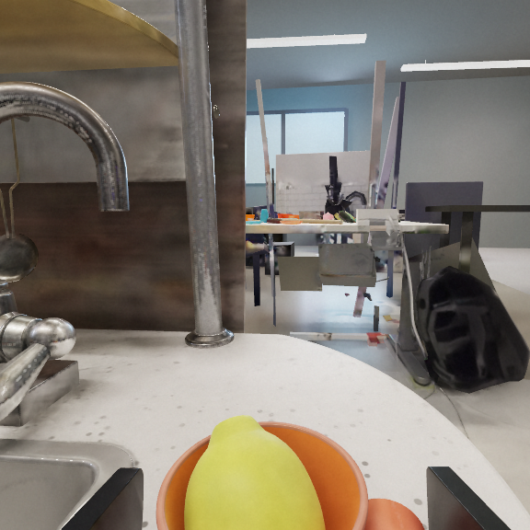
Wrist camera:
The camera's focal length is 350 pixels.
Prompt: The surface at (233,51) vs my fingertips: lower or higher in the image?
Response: Higher

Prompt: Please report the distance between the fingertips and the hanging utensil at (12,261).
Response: 29.4 centimetres

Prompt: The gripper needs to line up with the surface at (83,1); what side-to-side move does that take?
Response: Left: 11.7 centimetres

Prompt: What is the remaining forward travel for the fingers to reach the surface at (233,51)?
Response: 17.1 centimetres

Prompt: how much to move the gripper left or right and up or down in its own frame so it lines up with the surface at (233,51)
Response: Left: 4.4 centimetres, up: 27.1 centimetres

